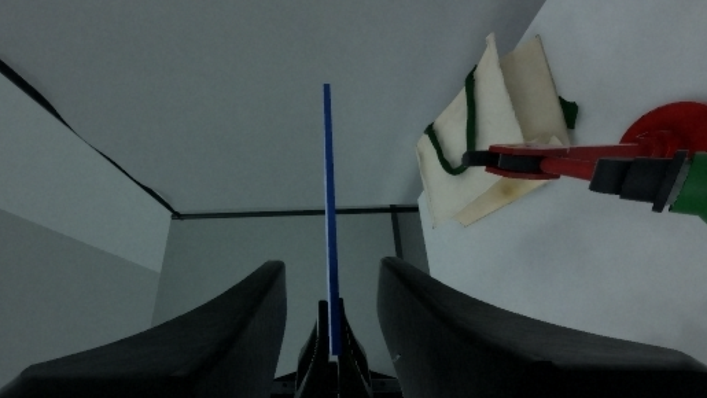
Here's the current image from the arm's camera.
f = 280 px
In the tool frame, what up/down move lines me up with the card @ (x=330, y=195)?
2.5 centimeters up
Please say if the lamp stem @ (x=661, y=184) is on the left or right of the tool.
Right
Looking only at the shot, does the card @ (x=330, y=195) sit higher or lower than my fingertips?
Higher
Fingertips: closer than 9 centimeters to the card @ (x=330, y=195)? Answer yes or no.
Yes
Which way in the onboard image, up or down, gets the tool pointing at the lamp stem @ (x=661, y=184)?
Up
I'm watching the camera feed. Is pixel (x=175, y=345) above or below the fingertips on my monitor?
Below
